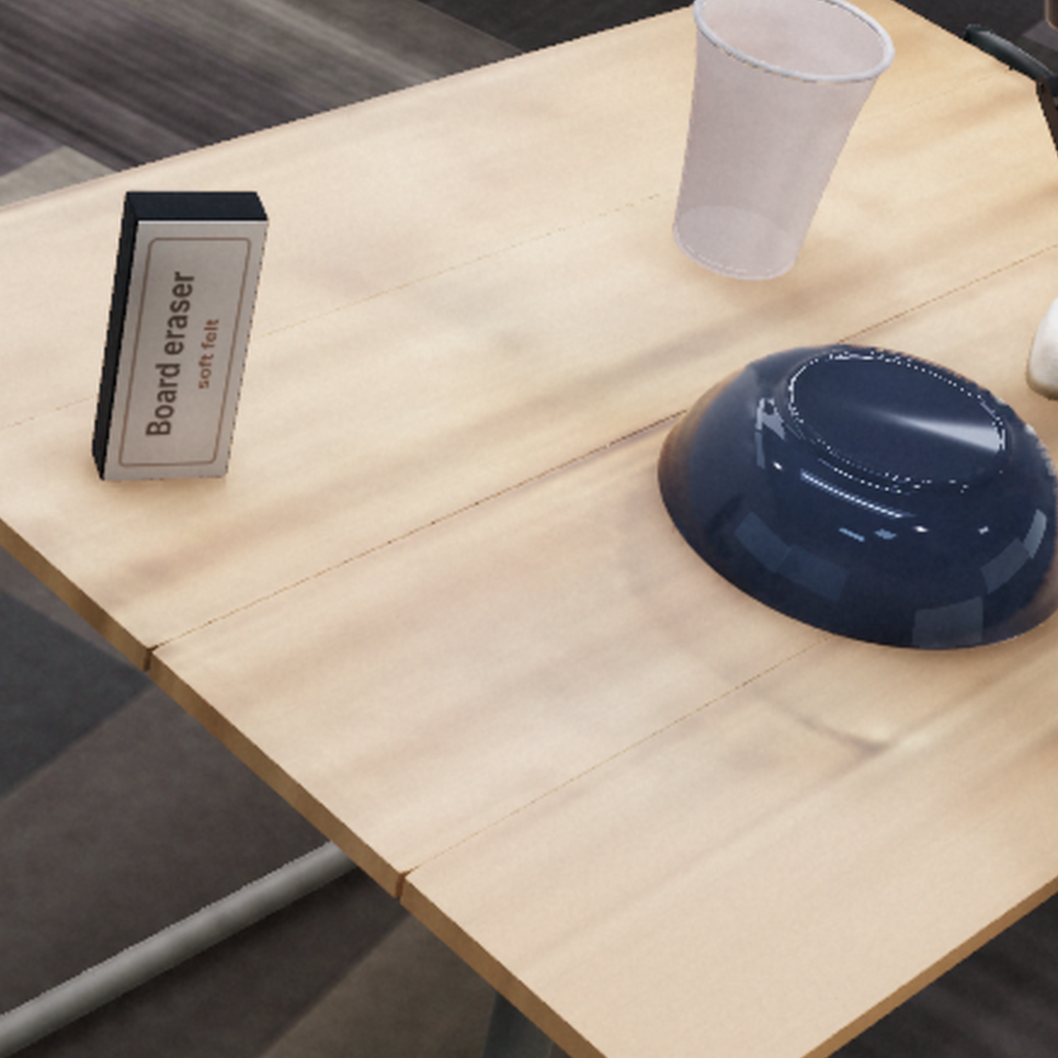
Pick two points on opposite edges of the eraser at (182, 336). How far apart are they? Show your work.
Actual span ≈ 6.0 cm
Endpoints: (106, 326), (247, 345)
Span in pixels = √((247 - 106)² + (345 - 326)²) = 142 px
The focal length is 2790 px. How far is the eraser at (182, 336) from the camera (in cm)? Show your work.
Depth = focal length × actual span / span in pixels = 2790 × 6.0 / 142 = 117.9 cm
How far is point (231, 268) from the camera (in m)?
1.159
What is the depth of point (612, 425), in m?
1.319
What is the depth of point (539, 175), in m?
1.502
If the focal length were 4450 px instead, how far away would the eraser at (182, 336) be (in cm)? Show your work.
Depth = focal length × actual span / span in pixels = 4450 × 6.0 / 142 = 188.0 cm
